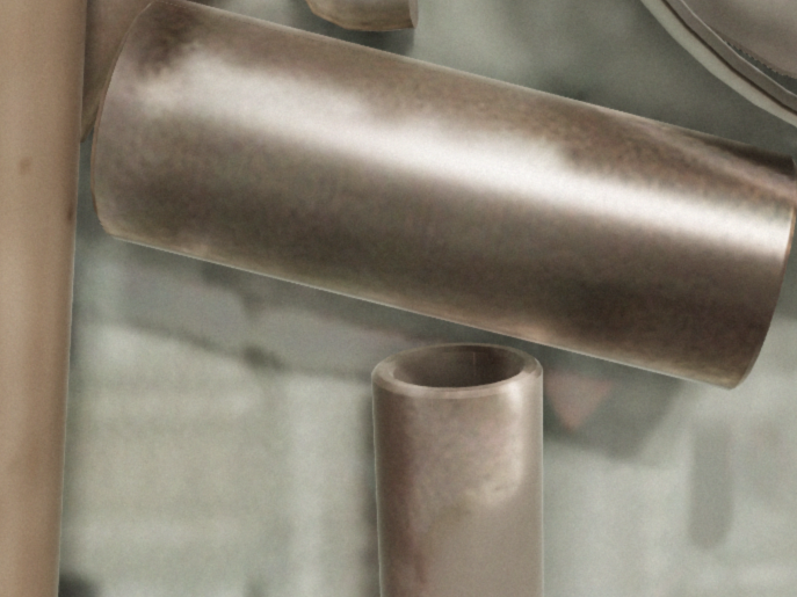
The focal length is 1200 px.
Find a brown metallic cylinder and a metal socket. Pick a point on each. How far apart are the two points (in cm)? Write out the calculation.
Brown metallic cylinder: at (640, 211), depth ≈ 17.2 cm
Metal socket: at (437, 456), depth ≈ 18.6 cm
Difference in the image plane ≈ 4.8 cm
Depth difference = 18.6 − 17.2 = 1.4 cm
Straight-line distance = √(difference in the image plane² + depth difference²) = √(4.8² + 1.4²) = 5.0 cm
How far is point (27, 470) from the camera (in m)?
0.183
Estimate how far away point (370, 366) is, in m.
0.210
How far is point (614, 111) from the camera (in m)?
0.184
